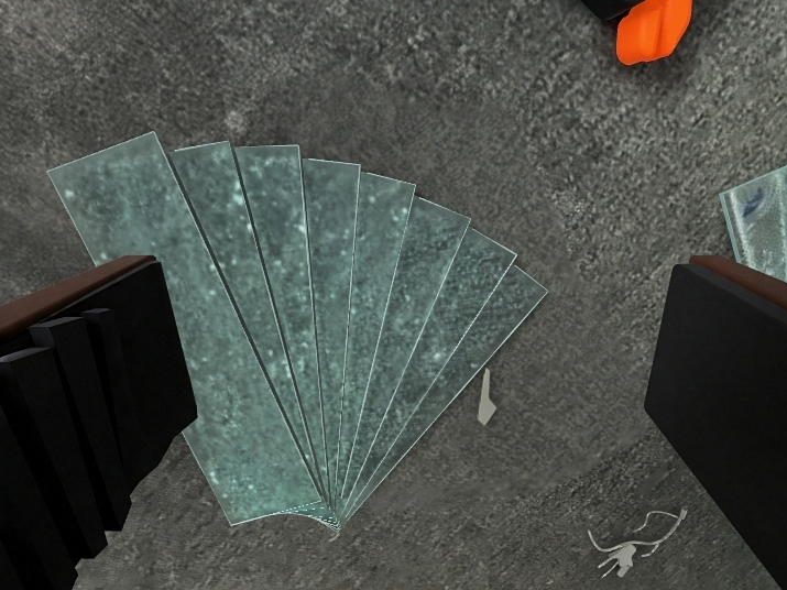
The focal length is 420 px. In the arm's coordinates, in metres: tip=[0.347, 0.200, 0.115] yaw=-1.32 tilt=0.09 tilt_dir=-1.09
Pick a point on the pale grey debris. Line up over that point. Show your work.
Pale grey debris: pixel (624, 557)
Where the gripper would land: (400, 222)
Offset right in the picture ~ 0.113 m
Offset up in the picture ~ -0.180 m
Picture right, in the arm's axes = (cos(yaw), sin(yaw)) = (cos(-1.32), sin(-1.32)) = (0.248, -0.969)
Picture up, in the arm's axes = (-sin(yaw), cos(yaw)) = (0.969, 0.248)
Move = offset right * picture right + offset up * picture up = 0.113 * (0.248, -0.969) + (-0.180) * (0.969, 0.248) = (-0.146, -0.154) m
Goal = tip + move = (0.347, 0.200) + (-0.146, -0.154) = (0.201, 0.046) m
Distance to move = sqrt((-0.146)**2 + (-0.154)**2) = 0.212 m
Lined up before moving (within 0.02 m)? 0.212 >= 0.02, so no
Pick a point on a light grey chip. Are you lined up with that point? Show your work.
Light grey chip: pixel (484, 410)
Where the gripper would land: (400, 222)
Offset right in the picture ~ 0.035 m
Offset up in the picture ~ -0.084 m
Picture right, in the arm's axes = (cos(yaw), sin(yaw)) = (cos(-1.32), sin(-1.32)) = (0.248, -0.969)
Picture up, in the arm's axes = (-sin(yaw), cos(yaw)) = (0.969, 0.248)
Move = offset right * picture right + offset up * picture up = 0.035 * (0.248, -0.969) + (-0.084) * (0.969, 0.248) = (-0.073, -0.055) m
Goal = tip + move = (0.347, 0.200) + (-0.073, -0.055) = (0.274, 0.145) m
Distance to move = sqrt((-0.073)**2 + (-0.055)**2) = 0.091 m
Lined up (within 0.02 m)? 0.091 >= 0.02, so no
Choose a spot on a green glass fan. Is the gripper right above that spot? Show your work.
Green glass fan: pixel (421, 299)
Where the gripper would land: (400, 222)
Offset right in the picture ~ 0.007 m
Offset up in the picture ~ -0.029 m
Picture right, in the arm's axes = (cos(yaw), sin(yaw)) = (cos(-1.32), sin(-1.32)) = (0.248, -0.969)
Picture up, in the arm's axes = (-sin(yaw), cos(yaw)) = (0.969, 0.248)
Move = offset right * picture right + offset up * picture up = 0.007 * (0.248, -0.969) + (-0.029) * (0.969, 0.248) = (-0.026, -0.014) m
Goal = tip + move = (0.347, 0.200) + (-0.026, -0.014) = (0.321, 0.186) m
Distance to move = sqrt((-0.026)**2 + (-0.014)**2) = 0.030 m
Lined up (within 0.02 m)? 0.030 >= 0.02, so no
